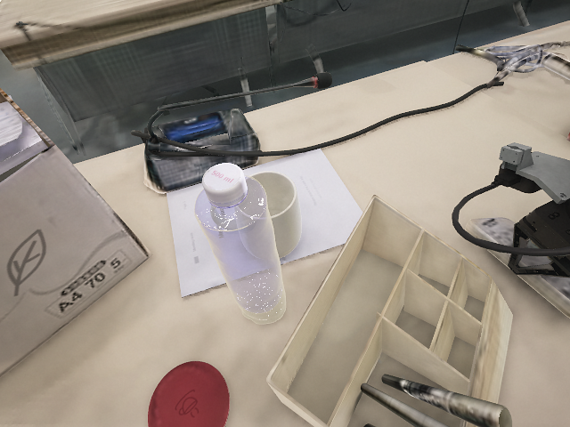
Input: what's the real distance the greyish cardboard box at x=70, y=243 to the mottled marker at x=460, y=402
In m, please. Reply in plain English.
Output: 0.413 metres or so.
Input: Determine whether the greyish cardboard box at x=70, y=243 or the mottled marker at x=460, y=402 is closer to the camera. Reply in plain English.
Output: Looks like the mottled marker.
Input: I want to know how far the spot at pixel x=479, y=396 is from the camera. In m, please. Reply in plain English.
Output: About 0.293 metres.
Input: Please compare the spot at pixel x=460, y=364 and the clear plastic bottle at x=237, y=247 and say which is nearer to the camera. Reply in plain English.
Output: The clear plastic bottle at x=237, y=247 is nearer.
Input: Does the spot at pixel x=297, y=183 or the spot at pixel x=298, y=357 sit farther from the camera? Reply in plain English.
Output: The spot at pixel x=297, y=183, it's more distant.
